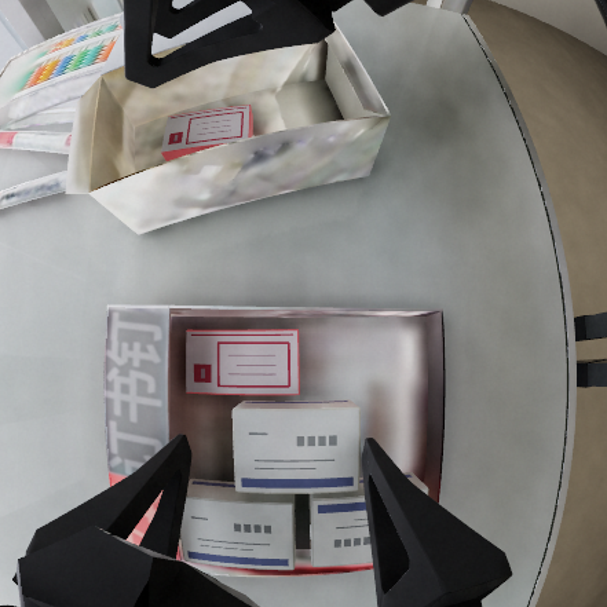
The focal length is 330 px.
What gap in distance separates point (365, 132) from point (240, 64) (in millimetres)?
98

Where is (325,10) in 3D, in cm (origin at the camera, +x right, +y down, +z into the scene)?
(0.7, -9.0, 7.2)

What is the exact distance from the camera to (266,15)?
6.5 cm

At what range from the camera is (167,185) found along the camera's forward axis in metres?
0.134

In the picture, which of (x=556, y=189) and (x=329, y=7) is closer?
(x=329, y=7)

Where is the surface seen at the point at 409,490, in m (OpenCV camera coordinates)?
(0.032, 0.056, 0.083)

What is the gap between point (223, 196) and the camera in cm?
15.9

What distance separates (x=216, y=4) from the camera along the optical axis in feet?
0.320

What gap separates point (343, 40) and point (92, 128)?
137 mm

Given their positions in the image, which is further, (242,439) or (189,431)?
(189,431)

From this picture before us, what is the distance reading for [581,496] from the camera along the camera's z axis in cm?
94.7

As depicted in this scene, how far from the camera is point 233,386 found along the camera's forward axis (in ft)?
0.469

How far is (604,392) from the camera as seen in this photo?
1.030 metres

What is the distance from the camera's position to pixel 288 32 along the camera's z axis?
7.2 cm

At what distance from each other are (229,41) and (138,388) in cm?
13.8

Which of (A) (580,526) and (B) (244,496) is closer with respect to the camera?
(B) (244,496)

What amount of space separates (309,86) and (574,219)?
1.656 metres

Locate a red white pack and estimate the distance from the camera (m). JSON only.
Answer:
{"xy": [238, 357], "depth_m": 0.145}
